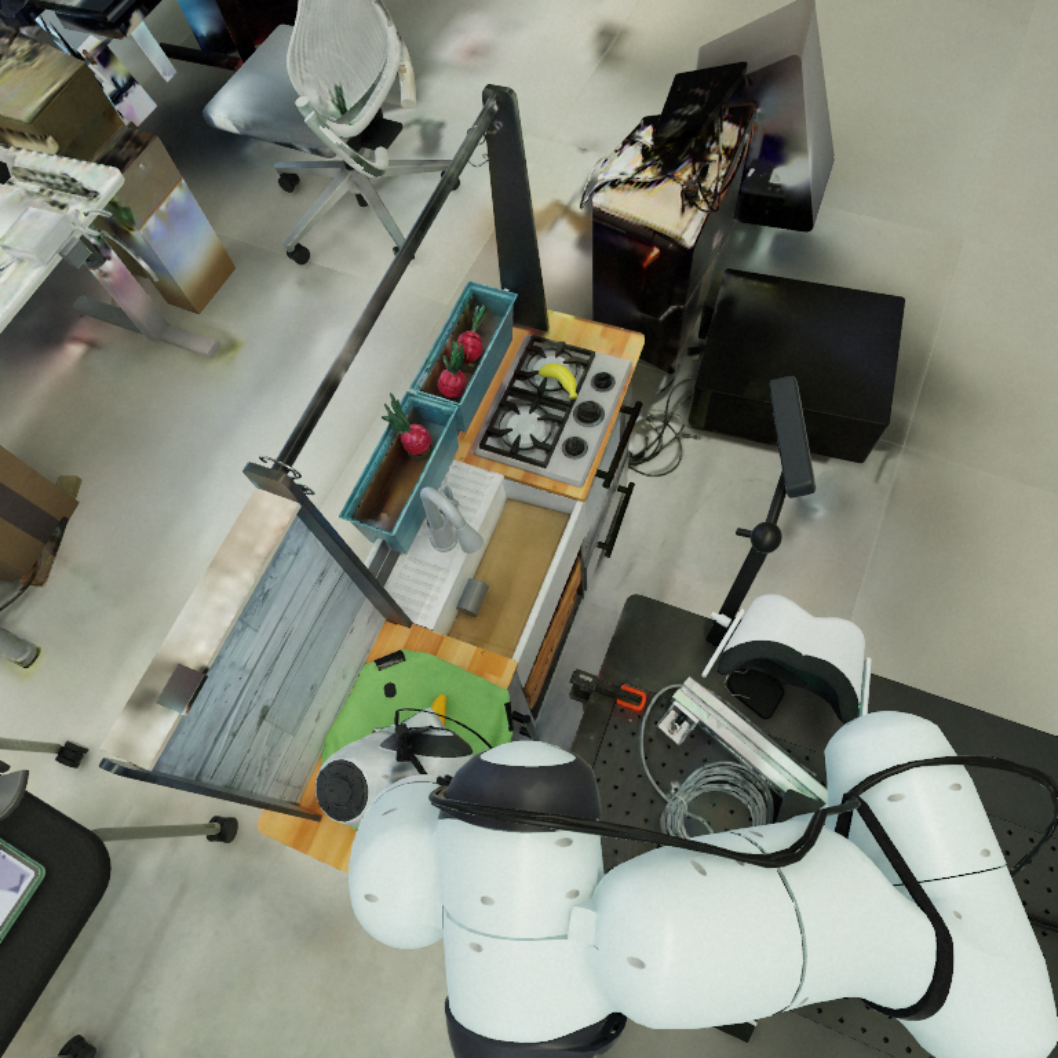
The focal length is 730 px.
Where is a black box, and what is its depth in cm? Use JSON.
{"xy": [825, 331], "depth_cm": 192.9}
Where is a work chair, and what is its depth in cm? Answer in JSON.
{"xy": [350, 69], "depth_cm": 195.1}
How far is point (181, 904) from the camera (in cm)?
165.4
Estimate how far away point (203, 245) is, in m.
2.308
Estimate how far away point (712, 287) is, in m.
2.266
